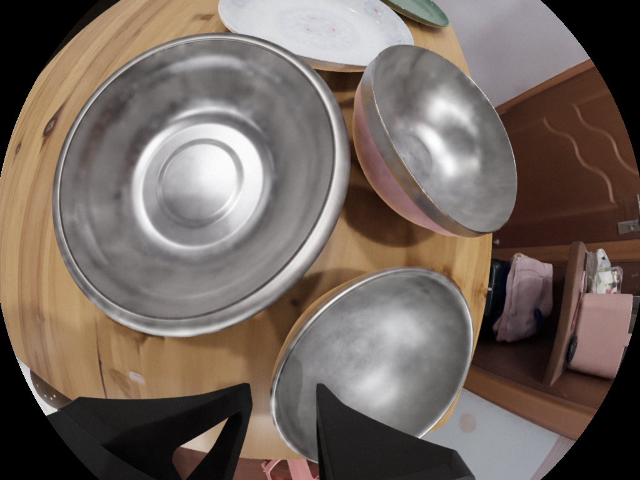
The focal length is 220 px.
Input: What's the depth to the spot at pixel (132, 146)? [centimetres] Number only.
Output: 9.9
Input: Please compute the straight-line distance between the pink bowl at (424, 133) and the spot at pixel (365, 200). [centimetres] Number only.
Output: 7.7
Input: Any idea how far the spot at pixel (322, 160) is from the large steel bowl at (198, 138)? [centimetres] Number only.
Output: 8.9
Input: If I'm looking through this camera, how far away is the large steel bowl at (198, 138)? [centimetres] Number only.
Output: 12.1
